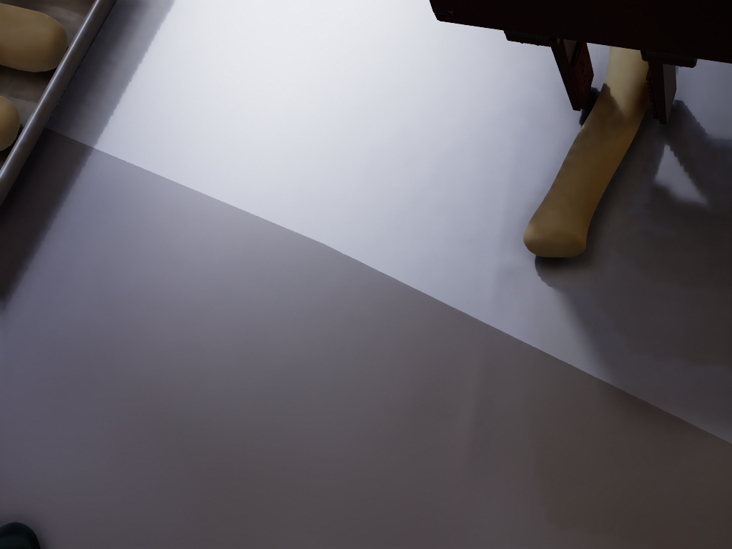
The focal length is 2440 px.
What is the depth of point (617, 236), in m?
1.230
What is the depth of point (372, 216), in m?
1.264
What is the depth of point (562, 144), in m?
1.261
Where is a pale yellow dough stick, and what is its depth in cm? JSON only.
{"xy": [593, 166], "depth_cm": 122.1}
